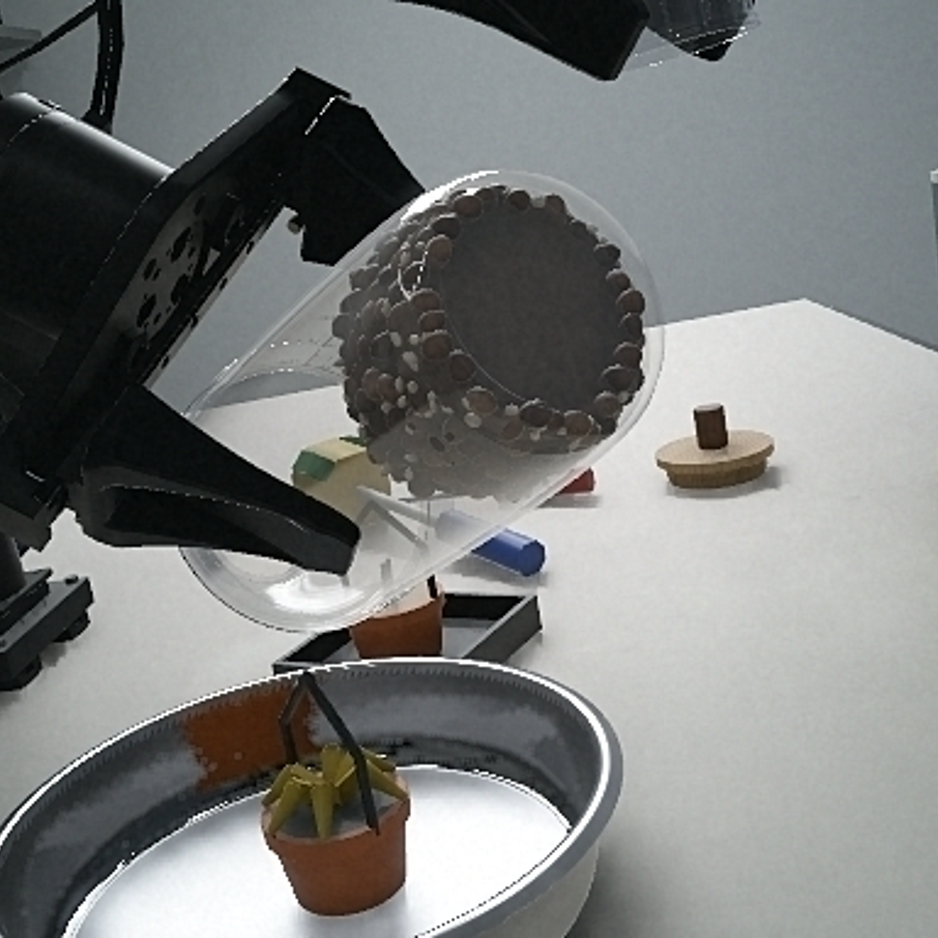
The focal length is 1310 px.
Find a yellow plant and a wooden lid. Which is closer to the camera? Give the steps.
Yellow plant: at (330, 819), depth ≈ 46.6 cm
Wooden lid: at (738, 458), depth ≈ 88.5 cm
Depths: 46.6 < 88.5
Answer: yellow plant
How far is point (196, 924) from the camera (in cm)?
49.4
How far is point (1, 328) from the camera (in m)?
0.380
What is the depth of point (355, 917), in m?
0.480
